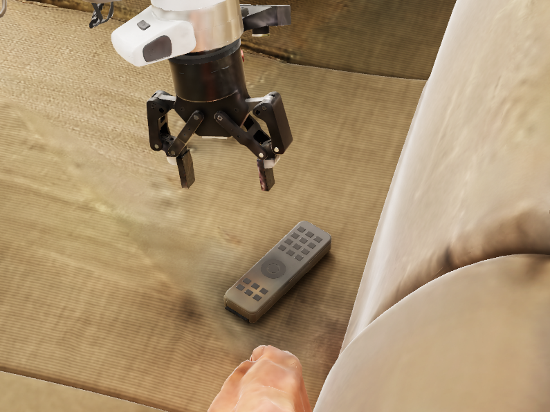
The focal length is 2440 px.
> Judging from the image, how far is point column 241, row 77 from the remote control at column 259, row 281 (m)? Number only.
0.21
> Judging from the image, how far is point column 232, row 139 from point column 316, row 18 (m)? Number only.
0.22
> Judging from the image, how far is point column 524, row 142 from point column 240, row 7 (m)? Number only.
0.45
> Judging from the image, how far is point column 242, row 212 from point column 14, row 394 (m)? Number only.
0.34
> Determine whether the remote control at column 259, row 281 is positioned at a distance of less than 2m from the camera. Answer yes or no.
no
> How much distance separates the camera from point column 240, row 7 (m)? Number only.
2.51
